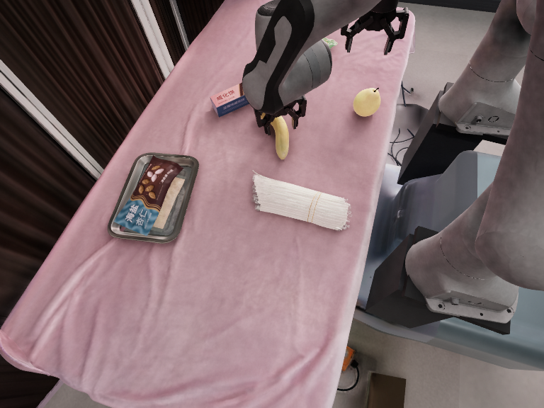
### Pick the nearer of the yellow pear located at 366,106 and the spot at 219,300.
the spot at 219,300

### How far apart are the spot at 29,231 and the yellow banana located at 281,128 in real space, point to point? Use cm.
69.4 cm

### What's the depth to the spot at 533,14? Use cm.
53.6 cm

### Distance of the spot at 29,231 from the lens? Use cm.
75.5 cm

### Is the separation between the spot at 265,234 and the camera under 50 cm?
no

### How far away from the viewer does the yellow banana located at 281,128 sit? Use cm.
84.1 cm

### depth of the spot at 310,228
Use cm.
73.9 cm

